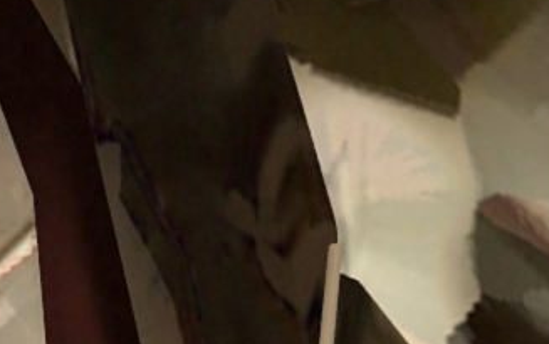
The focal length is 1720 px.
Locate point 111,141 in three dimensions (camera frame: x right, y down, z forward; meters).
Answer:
(-0.033, -0.006, 0.351)

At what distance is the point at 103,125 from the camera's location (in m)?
0.35

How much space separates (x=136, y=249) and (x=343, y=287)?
1.71 inches

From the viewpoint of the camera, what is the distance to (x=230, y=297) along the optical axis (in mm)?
312

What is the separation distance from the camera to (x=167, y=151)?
0.33m

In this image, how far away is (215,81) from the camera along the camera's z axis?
320 millimetres

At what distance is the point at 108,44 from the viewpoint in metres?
0.35

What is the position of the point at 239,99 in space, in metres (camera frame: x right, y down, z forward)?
(-0.006, -0.013, 0.314)

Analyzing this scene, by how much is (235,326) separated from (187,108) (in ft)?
0.15

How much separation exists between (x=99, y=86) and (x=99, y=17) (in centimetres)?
1.5

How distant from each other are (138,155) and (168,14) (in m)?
0.03

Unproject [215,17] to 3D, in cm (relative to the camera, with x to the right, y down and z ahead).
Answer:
(-1.1, -2.9, 32.2)

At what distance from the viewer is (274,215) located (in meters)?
0.30

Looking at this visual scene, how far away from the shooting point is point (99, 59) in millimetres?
357

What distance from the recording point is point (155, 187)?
0.34m

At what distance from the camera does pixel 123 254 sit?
13.56 inches
